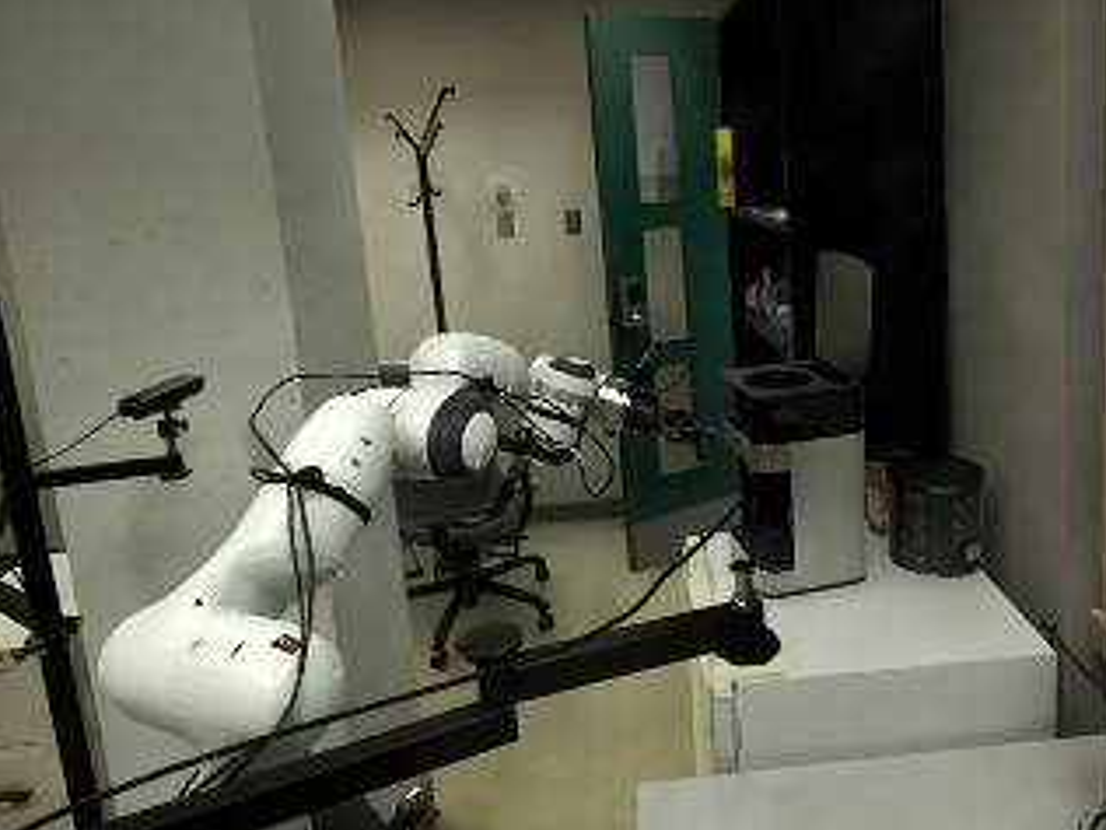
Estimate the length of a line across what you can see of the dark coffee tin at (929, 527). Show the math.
Physical span ~ 15.5 cm
Opposite edges: (889, 527), (982, 527)
Apparent span = 982 - 889 = 93 px
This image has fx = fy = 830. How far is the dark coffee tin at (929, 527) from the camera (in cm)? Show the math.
Distance = focal length * physical span / apparent span = 830 * 15.5 / 93 = 138.3 cm
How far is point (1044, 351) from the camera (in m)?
1.296
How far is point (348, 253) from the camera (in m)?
1.766
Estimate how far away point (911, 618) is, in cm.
132.6
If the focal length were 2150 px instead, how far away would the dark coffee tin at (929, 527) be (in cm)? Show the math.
Distance = focal length * physical span / apparent span = 2150 * 15.5 / 93 = 358.3 cm
